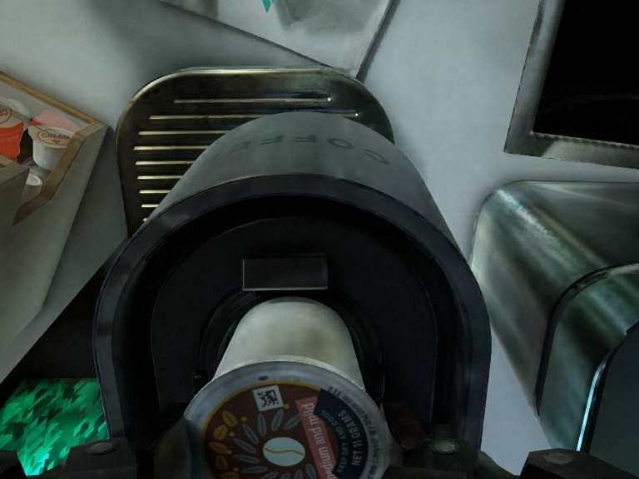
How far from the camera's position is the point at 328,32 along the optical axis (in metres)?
0.411

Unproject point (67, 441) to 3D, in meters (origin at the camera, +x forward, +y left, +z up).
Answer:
(0.230, 0.100, -0.080)

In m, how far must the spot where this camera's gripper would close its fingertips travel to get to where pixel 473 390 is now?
0.061

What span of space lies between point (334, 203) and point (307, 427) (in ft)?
0.210

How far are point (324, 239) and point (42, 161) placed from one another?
324mm

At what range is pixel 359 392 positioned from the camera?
131 mm

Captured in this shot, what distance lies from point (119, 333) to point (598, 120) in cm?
54.3

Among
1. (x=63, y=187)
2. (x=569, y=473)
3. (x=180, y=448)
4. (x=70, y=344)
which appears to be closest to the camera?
(x=569, y=473)

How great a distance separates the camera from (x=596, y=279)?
29.9cm

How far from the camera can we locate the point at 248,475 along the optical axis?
14.0 cm

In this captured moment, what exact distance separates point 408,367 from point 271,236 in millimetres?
61

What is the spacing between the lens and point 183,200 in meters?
0.154

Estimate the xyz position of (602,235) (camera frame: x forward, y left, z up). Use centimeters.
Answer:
(33.7, -16.5, 0.2)

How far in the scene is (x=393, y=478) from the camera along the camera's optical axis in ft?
0.262

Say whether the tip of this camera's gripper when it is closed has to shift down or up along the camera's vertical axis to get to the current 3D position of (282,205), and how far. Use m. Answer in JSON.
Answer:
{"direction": "up", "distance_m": 0.062}

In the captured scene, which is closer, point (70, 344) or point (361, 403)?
point (361, 403)

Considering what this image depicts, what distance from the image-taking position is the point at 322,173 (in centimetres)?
15.3

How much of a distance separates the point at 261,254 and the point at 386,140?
93mm

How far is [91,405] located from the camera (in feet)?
0.820

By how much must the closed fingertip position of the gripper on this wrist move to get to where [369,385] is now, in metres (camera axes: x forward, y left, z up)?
(0.026, -0.024, 0.008)

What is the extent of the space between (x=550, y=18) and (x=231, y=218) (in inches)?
13.38

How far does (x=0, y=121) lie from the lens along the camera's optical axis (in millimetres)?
403

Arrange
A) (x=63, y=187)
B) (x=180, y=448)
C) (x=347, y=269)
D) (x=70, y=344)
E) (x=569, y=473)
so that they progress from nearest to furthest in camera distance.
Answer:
(x=569, y=473) < (x=180, y=448) < (x=347, y=269) < (x=70, y=344) < (x=63, y=187)

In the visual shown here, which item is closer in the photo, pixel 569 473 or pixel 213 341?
pixel 569 473

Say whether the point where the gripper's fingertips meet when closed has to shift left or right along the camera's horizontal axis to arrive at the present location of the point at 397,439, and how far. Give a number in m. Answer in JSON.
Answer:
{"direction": "right", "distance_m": 0.024}

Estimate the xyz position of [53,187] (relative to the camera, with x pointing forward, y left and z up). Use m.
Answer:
(0.382, 0.176, 0.034)

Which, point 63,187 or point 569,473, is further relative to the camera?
point 63,187
